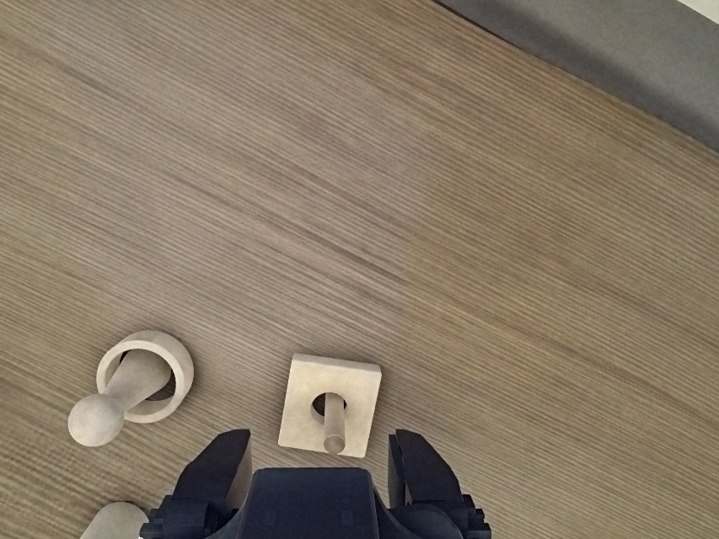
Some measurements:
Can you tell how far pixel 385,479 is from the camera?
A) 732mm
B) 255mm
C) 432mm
B)
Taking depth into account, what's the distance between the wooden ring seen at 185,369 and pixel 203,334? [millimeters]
19mm
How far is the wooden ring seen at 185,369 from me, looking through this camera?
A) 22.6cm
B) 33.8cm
A)
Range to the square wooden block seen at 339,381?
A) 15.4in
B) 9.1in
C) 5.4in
B)
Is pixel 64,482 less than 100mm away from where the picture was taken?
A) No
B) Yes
A)
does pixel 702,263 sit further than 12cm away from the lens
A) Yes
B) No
A)
